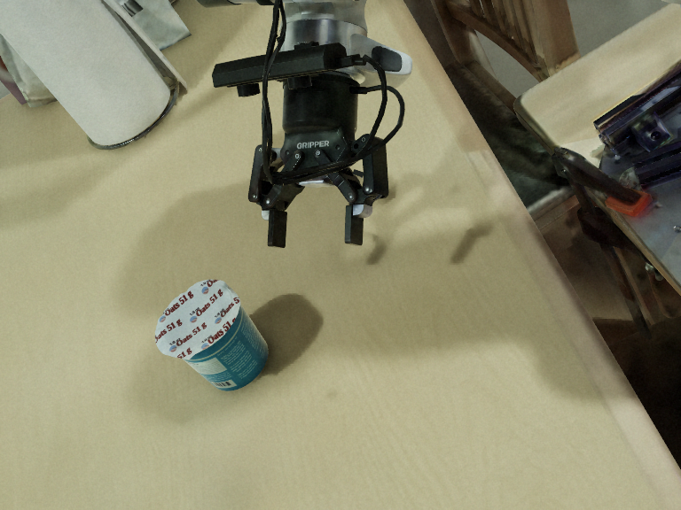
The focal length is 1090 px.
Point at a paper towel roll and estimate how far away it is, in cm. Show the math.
Pixel: (128, 92)
Edges: (46, 87), (130, 16)
Apparent size = √((130 − 46)² + (87 − 16)²) = 110 px
True size ≈ 14.9 cm
Depth = focal length × true size ÷ apparent size = 1090 × 14.9 ÷ 110 = 147.6 cm
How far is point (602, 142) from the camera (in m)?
1.127
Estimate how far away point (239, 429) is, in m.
1.094
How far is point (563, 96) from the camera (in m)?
1.221
